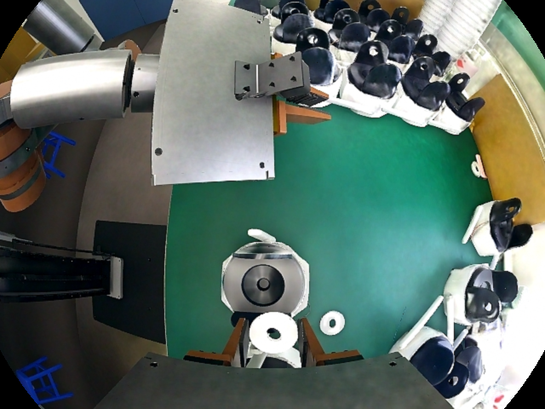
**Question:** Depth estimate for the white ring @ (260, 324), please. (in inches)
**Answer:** 6.3 inches.

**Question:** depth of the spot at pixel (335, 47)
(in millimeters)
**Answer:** 382 millimeters.

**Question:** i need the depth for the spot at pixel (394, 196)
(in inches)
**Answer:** 14.0 inches.

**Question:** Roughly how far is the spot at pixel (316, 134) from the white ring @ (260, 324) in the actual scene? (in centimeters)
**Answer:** 34.1 centimeters.

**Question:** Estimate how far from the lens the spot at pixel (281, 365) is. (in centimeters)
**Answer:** 22.8 centimeters.

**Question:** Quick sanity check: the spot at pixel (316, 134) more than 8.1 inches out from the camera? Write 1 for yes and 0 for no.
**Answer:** 1

